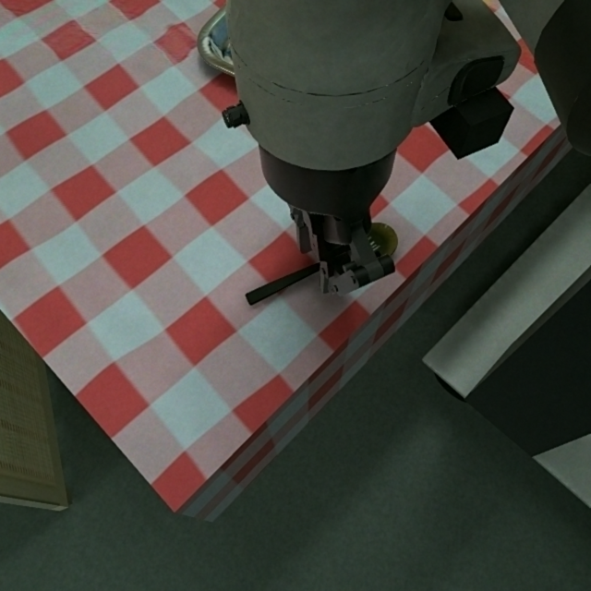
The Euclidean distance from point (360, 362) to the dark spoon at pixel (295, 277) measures 0.153 meters.
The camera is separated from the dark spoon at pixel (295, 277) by 0.418 meters.
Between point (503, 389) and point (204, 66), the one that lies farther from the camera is point (503, 389).
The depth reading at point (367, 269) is 0.308 meters.
